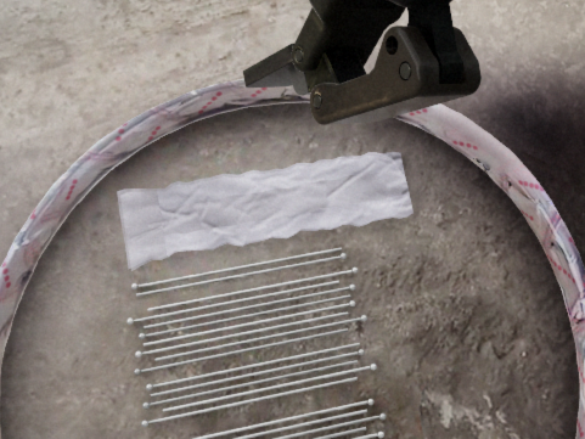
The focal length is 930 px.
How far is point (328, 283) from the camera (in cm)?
72.4
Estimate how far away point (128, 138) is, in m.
0.686
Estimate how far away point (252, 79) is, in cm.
35.8
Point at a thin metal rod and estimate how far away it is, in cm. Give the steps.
Position in the image: (307, 263)
Edge pixels: (136, 294), (346, 255)
Span in the image = √((346 − 136)² + (294 − 255)²) = 214 px
True span ≈ 16.1 cm
Depth = focal length × true span / span in the image = 930 × 16.1 / 214 = 70.0 cm
